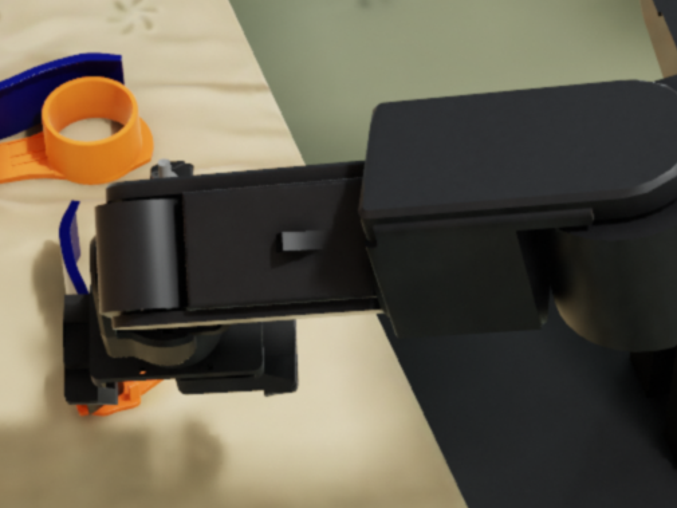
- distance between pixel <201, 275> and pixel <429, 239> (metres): 0.13
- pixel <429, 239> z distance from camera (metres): 1.13
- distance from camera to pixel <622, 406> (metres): 2.19
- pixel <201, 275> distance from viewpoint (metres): 1.19
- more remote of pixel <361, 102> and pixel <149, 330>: pixel <361, 102>
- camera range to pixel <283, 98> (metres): 2.82
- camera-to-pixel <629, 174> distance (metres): 1.10
